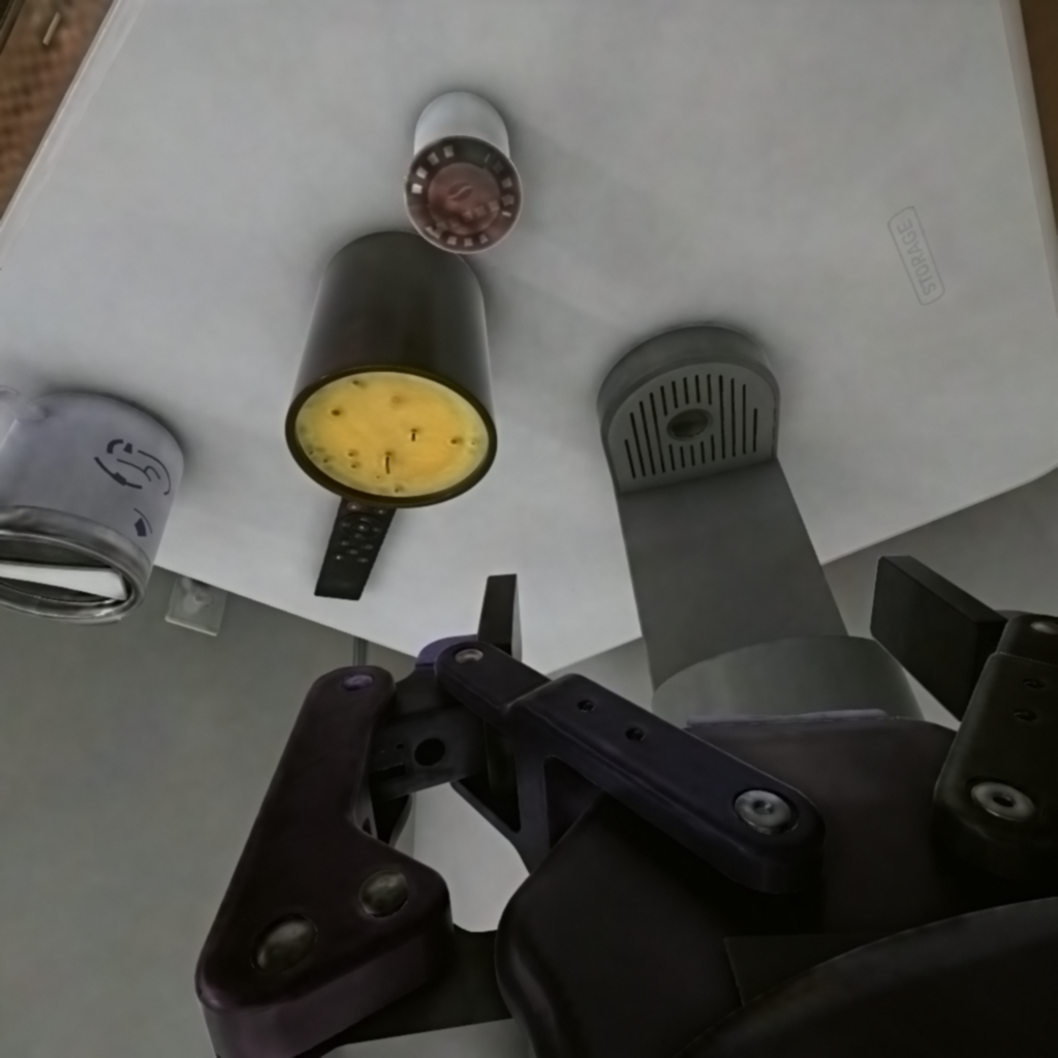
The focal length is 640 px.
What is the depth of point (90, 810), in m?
0.76
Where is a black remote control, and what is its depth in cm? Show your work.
Pixel: (345, 577)
Edges: (327, 544), (375, 558)
Apparent size = √((375 - 327)² + (558 - 544)²) = 50 px
Real size ≈ 3.9 cm
Depth = focal length · real size / apparent size = 640 · 3.9 / 50 = 49.9 cm
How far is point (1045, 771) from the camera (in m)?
0.07
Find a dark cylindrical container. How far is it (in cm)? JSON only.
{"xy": [381, 384], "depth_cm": 26.1}
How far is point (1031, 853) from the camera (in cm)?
6.3
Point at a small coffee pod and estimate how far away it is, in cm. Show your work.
Pixel: (461, 190)
Edges: (403, 190), (510, 159)
Apparent size = √((510 - 403)² + (190 - 159)²) = 111 px
Real size ≈ 4.2 cm
Depth = focal length · real size / apparent size = 640 · 4.2 / 111 = 24.2 cm
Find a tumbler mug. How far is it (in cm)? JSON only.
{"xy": [56, 477], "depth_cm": 32.8}
